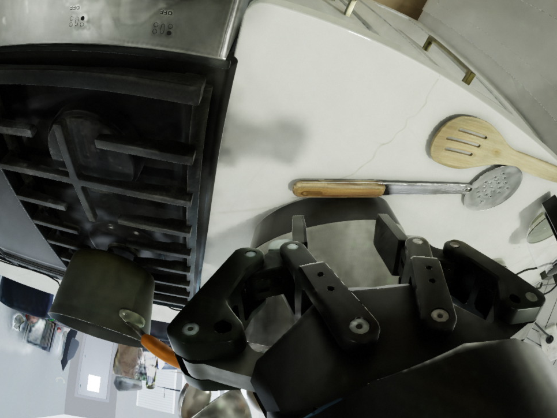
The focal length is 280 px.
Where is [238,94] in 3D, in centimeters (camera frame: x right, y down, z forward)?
(-3.1, -8.9, 20.2)

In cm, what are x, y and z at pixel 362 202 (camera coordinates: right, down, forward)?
(8.8, -0.7, 28.1)

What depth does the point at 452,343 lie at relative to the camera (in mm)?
63

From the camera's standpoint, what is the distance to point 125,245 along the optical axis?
1.358 ft

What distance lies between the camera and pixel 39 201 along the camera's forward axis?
25.8cm

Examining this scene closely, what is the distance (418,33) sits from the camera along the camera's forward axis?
1.706ft

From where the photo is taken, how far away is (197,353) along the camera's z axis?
7.1 cm

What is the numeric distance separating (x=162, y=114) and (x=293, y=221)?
17.5 cm

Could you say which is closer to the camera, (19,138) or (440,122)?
(440,122)

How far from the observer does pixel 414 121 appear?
0.710 ft

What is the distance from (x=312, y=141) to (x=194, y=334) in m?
0.201

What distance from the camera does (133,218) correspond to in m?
0.291

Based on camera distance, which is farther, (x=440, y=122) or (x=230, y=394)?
(x=440, y=122)

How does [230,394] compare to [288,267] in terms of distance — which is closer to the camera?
[288,267]

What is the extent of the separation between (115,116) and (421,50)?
17.10 inches

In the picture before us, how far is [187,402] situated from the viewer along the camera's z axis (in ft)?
0.832

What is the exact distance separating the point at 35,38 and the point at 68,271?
0.312 meters
